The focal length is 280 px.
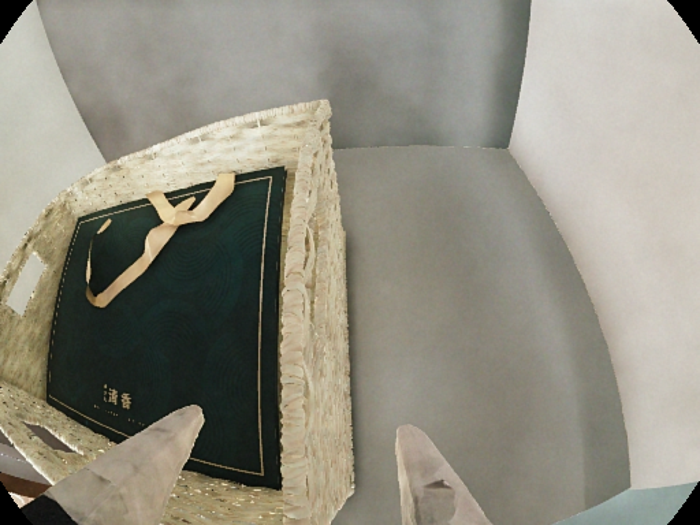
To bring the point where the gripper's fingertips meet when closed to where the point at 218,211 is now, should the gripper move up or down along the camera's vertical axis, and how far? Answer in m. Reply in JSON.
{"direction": "up", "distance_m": 0.098}

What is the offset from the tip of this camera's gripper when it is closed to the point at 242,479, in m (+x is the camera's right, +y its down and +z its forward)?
(-0.056, 0.094, 0.072)

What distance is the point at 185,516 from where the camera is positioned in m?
0.06

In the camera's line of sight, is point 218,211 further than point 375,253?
No

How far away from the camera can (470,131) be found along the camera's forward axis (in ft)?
1.21

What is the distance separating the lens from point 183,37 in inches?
9.99

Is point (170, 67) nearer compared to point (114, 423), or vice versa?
point (114, 423)

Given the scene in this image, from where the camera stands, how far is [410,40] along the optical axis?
0.27 m

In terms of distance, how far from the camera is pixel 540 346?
0.20 metres

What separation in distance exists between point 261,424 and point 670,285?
0.31 m

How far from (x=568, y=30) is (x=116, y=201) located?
535 mm

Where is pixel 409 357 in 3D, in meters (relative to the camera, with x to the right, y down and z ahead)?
(0.046, 0.074, 0.209)

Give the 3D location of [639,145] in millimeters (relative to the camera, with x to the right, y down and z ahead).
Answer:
(230, -93, 127)

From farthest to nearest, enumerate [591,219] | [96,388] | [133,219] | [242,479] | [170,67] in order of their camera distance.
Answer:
[170,67] > [133,219] > [591,219] > [96,388] > [242,479]

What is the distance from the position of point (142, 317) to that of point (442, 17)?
455 mm

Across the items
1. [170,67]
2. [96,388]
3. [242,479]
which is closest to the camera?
[242,479]

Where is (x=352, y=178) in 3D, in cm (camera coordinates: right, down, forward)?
(0.3, -10.9, 35.9)

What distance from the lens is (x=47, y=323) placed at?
0.20m

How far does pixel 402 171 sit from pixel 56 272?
0.48 m

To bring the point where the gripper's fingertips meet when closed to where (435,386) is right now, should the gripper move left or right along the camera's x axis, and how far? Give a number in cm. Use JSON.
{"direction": "right", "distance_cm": 8.1}

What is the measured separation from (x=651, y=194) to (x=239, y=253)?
0.33 metres

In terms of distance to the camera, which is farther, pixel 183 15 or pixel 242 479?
pixel 183 15

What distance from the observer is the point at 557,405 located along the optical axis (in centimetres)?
16.3

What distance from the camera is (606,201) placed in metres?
0.18

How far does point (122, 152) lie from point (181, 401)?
0.49 metres

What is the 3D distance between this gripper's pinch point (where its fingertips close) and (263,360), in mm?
110

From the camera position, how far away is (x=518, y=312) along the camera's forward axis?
21.9 centimetres
